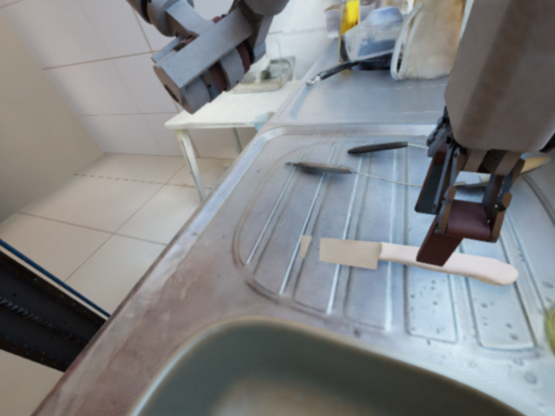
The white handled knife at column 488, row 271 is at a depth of 22.8 centimeters.
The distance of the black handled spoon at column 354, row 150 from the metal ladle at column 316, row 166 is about 8.0 centimeters.
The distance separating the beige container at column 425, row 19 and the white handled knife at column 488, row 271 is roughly 62.8 centimeters.
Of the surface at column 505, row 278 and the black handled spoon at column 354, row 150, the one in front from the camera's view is the surface at column 505, row 278.
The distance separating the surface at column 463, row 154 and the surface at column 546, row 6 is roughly 6.8 centimeters.
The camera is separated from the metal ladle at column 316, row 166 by 39.7 centimeters.
